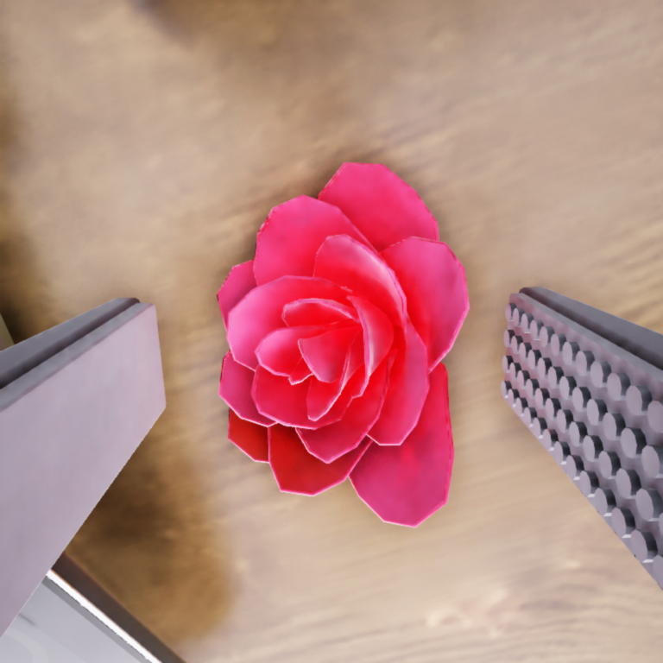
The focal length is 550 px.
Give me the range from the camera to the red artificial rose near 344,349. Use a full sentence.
The distance between the lens and the red artificial rose near 344,349 is 9.3cm.
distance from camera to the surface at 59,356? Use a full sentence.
From the viewpoint of this photo, the surface at 59,356 is 6.7cm away.
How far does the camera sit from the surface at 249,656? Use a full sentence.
From the viewpoint of this photo, the surface at 249,656 is 14.1cm away.
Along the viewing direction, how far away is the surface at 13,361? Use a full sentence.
From the lens, the surface at 13,361 is about 6.3cm away.
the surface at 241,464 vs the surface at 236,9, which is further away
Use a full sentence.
Out of the surface at 241,464 and the surface at 236,9, the one further from the camera is the surface at 241,464.
